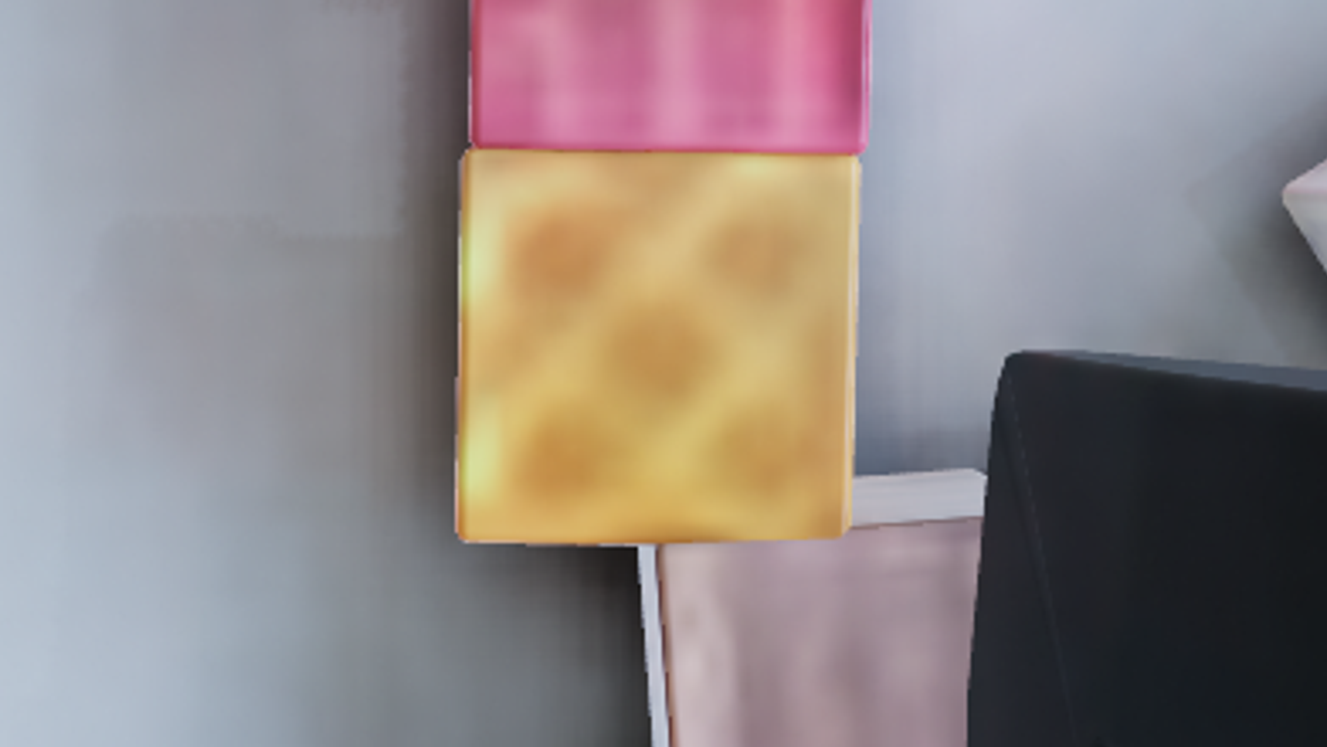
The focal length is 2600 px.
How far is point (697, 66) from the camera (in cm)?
13.1
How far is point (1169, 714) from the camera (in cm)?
6.0
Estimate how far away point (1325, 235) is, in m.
0.15
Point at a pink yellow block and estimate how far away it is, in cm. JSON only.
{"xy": [602, 110], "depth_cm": 13.1}
